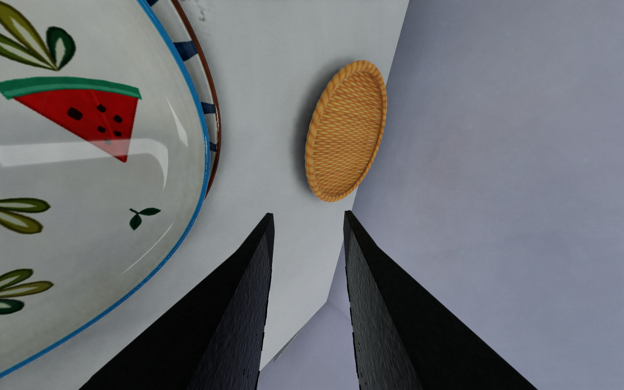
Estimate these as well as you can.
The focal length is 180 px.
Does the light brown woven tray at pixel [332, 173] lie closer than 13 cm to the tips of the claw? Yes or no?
No.
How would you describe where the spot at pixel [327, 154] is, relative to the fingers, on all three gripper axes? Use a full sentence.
To land the fingertips on the spot at pixel [327, 154], translate the gripper 2.1 cm to the right, 0.8 cm up and 16.2 cm forward.
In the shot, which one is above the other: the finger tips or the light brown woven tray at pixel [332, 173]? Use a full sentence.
In the shot, the light brown woven tray at pixel [332, 173] is above the finger tips.
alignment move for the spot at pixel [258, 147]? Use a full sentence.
The alignment correction needed for the spot at pixel [258, 147] in the gripper's own frame is 5.0 cm to the left and 2.8 cm up.
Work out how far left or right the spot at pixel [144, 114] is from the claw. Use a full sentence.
The TCP must translate sideways to align with the spot at pixel [144, 114], by 8.9 cm to the left.
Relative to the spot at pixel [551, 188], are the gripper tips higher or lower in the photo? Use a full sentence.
In the photo, the gripper tips appear lower than the spot at pixel [551, 188].
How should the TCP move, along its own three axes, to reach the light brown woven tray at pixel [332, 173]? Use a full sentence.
Shift 3.0 cm to the right, 2.2 cm down and 17.8 cm forward.
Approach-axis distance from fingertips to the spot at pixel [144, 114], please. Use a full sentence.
In the gripper's forward direction, the gap from the tips to the spot at pixel [144, 114] measures 2.9 cm.
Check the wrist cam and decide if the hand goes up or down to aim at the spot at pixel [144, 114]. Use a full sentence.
From the wrist cam's viewpoint, getting the tool on the spot at pixel [144, 114] means going up.
